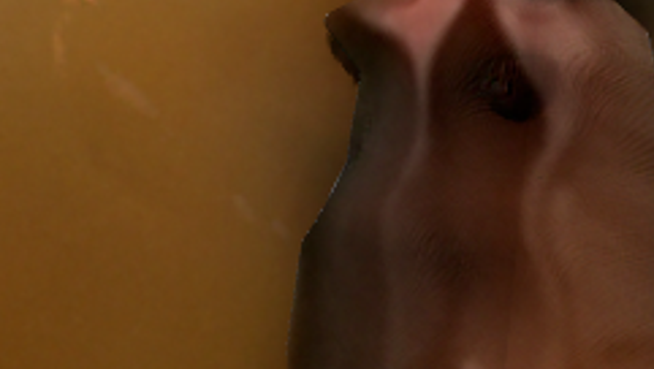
Find the depth of pixel (82,280). Report lengths in inches.
28.1 inches
Quick one: depth of pixel (196,166), in inches?
28.2 inches
What's the z-distance of the reddish-brown cloth at (487,253) from the camera, in inches?
27.8 inches
Tell me the distance between the camera and pixel (270,275). Report lengths in inches.
28.1 inches
how far away is pixel (115,199) from the camera in this shot
Report lengths in inches.
28.2 inches
Estimate how far from the lens pixel (354,175) is. Report lengths in inches.
27.9 inches
What's the depth to pixel (275,275), in inches?
28.1 inches
